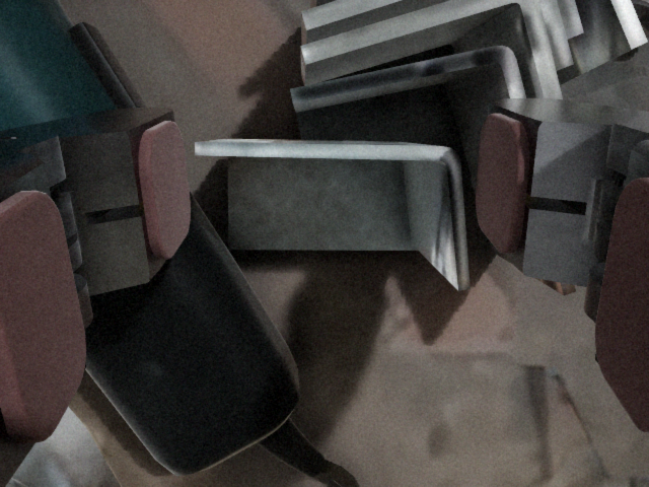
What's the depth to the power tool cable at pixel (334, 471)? 21.9 cm.
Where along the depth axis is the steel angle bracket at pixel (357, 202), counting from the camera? 21.7 cm.
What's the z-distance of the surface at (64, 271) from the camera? 7.6 cm.
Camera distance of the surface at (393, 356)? 23.3 cm.
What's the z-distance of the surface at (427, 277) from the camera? 23.0 cm.
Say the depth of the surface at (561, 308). 23.0 cm.
